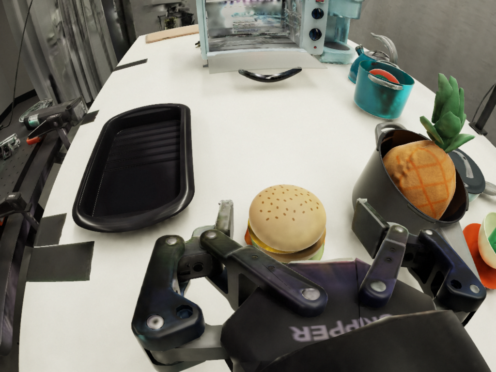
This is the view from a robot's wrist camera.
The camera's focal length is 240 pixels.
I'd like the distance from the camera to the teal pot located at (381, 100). 37.6 centimetres
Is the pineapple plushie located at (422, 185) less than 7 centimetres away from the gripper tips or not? nope
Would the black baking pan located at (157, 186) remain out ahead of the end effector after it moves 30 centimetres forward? nope
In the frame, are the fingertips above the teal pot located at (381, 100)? nope
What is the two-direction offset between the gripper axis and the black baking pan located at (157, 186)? left: 14.6 centimetres, down: 3.3 centimetres
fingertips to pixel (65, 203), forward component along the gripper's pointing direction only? 9.9 centimetres
